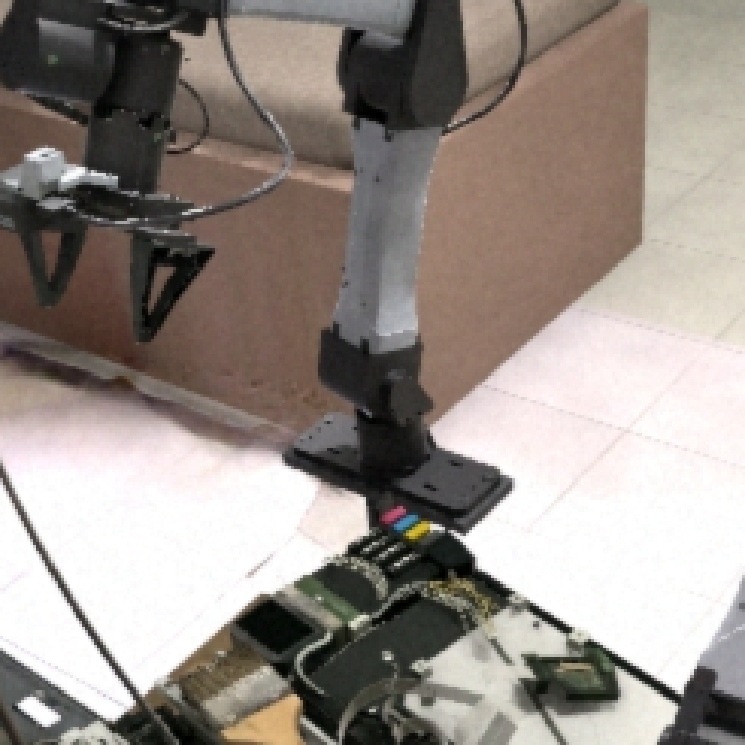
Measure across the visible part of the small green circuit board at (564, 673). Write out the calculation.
Physical size ≈ 5.9 cm
Endpoints: (533, 673), (614, 673)
Apparent size = 614 - 533 = 81 px
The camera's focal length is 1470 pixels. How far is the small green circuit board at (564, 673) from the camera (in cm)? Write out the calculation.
Distance = focal length * physical size / apparent size = 1470 * 5.9 / 81 = 107.1 cm
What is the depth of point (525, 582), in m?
2.185
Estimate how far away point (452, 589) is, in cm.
113.1
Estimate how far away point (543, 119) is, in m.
2.516
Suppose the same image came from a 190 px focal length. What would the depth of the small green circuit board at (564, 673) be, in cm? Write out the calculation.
Distance = focal length * physical size / apparent size = 190 * 5.9 / 81 = 13.8 cm
